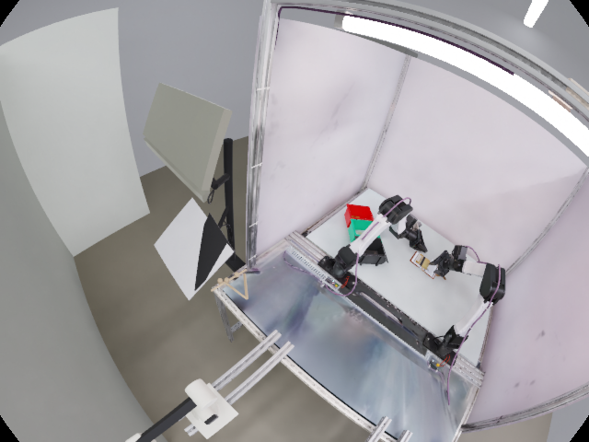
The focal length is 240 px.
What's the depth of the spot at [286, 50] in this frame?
534mm

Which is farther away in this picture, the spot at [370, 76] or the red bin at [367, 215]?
the red bin at [367, 215]

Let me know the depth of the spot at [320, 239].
1227mm

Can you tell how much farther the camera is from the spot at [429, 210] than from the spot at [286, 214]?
353mm

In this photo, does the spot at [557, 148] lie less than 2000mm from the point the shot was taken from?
yes

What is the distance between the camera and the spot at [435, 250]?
1298mm

